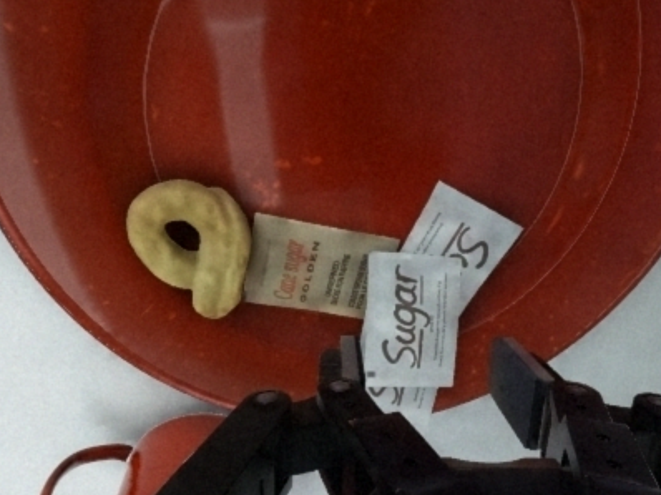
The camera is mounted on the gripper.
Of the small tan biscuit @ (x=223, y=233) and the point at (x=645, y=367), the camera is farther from the point at (x=645, y=367).
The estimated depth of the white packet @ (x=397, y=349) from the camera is 0.200 meters.
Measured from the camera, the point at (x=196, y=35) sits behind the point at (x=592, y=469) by 0.085 meters.
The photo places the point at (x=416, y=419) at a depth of 0.212 meters.
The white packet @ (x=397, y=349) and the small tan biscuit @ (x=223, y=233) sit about 0.090 meters from each other.
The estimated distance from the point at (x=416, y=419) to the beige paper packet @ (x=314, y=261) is 0.091 meters.
